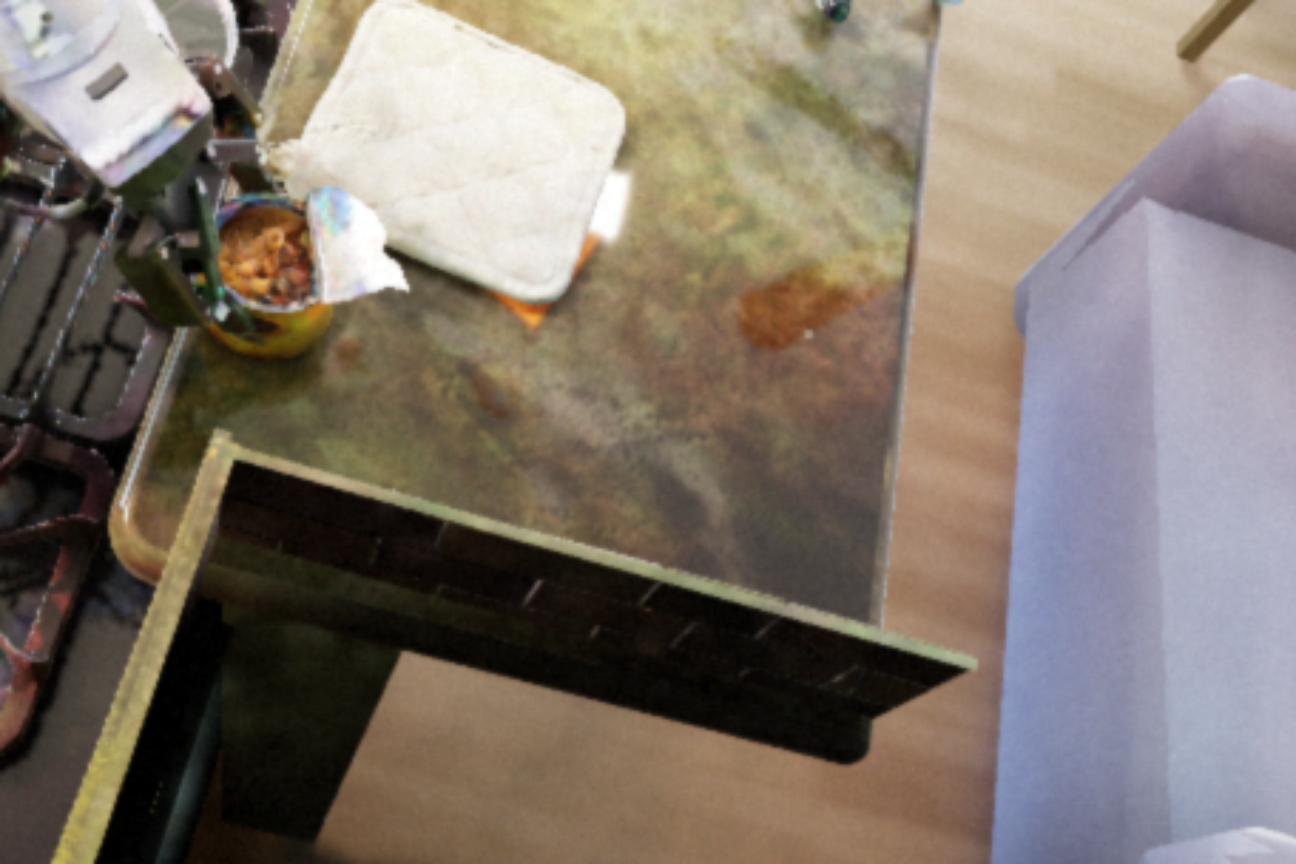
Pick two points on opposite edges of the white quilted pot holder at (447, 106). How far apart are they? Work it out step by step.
True size ~ 20.0 cm
Opposite edges: (326, 89), (593, 210)
Size in pixels = sqrt((593 - 326)**2 + (210 - 89)**2) = 293 px
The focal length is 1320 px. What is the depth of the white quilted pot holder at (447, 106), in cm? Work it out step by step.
Distance = focal length * true size / size in pixels = 1320 * 20.0 / 293 = 90.1 cm
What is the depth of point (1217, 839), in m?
1.489
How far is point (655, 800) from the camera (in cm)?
192.7
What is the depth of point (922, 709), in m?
2.084
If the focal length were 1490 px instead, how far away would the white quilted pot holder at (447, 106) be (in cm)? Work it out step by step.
Distance = focal length * true size / size in pixels = 1490 * 20.0 / 293 = 101.7 cm
